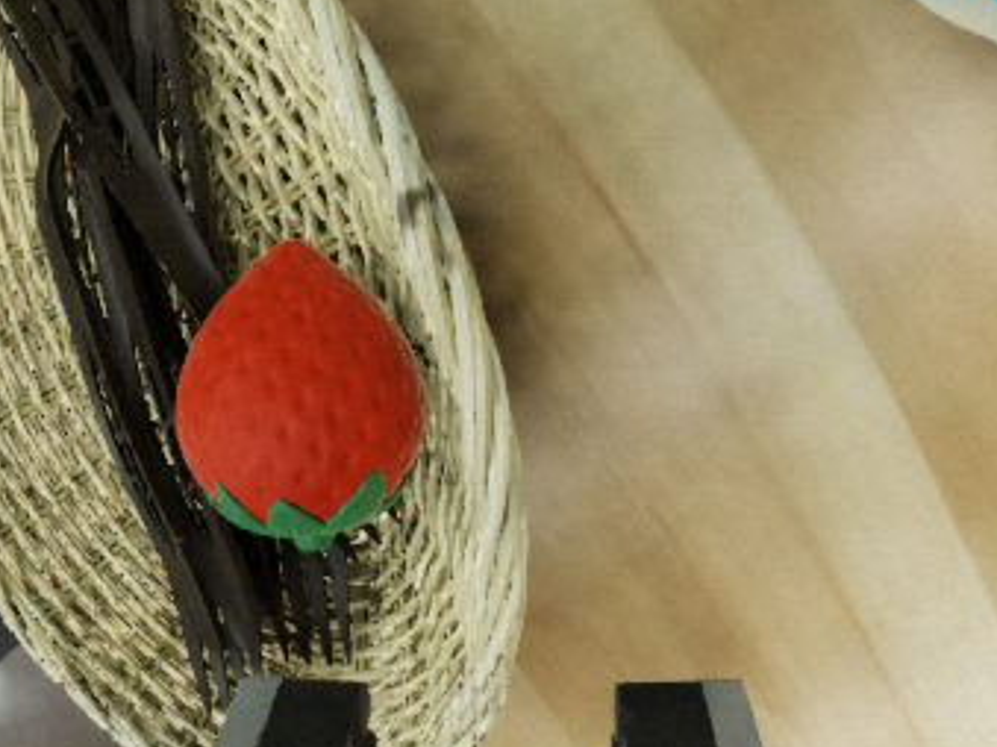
Do we move right or left to line up with the fork near x=166, y=536? -> Left.
Based on this wrist cam shot, is the black fork near x=110, y=269 left of where the TCP is now? Answer yes or no. -> Yes.
Should the arm shift up or down, in the image from its camera, to be aimed at the red strawberry near x=307, y=416? -> Up.
How far from the tips of my gripper is point x=480, y=92? Write numbers in words. -> One hundred twelve millimetres.
tcp to the black fork near x=110, y=269 along the approach axis, how far
Write numbers in words. -> Eighty-five millimetres.
Compute the lateral displacement of the red strawberry near x=307, y=416 from the center of the fingertips. Write numbers in words. -> Thirty millimetres left.
